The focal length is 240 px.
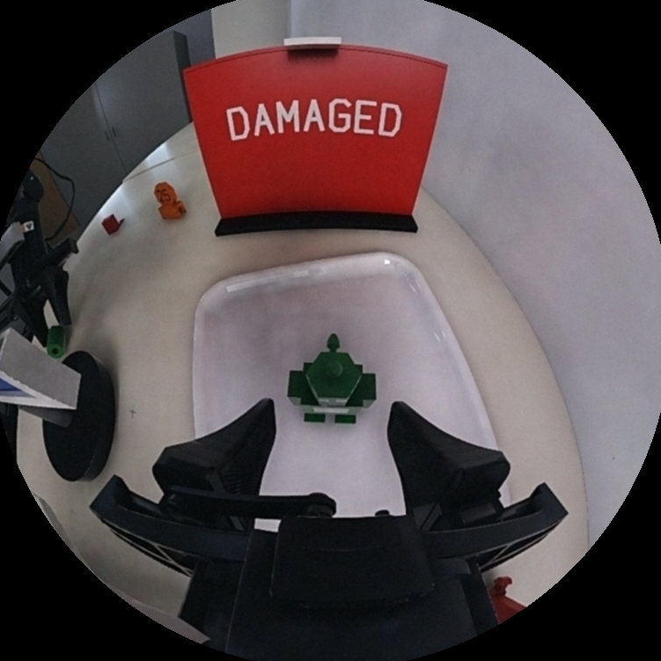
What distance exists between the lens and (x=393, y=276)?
0.204m

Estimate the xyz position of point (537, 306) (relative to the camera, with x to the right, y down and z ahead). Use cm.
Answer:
(21.1, -2.4, 17.3)

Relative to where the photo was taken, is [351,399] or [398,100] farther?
[398,100]

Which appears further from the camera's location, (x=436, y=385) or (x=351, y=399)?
(x=436, y=385)

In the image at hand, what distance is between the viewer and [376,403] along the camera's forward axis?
14.9 centimetres

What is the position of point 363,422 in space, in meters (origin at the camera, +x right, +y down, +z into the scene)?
(0.022, 0.059, 0.142)

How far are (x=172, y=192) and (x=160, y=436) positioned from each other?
0.971ft

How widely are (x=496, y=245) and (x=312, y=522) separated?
0.963 feet

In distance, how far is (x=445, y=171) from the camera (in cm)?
24.4

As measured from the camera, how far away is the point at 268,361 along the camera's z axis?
0.531 feet

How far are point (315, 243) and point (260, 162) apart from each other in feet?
0.343

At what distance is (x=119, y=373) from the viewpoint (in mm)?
152

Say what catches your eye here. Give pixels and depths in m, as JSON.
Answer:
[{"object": "stand", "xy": [86, 394], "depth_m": 0.120}, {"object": "orange sign", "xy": [165, 197], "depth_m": 0.234}]

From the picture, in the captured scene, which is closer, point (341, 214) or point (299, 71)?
point (299, 71)

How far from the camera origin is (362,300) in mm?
189

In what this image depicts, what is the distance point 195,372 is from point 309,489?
0.109 meters

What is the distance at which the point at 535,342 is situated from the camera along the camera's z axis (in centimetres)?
17.7

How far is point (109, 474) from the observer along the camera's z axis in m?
0.107
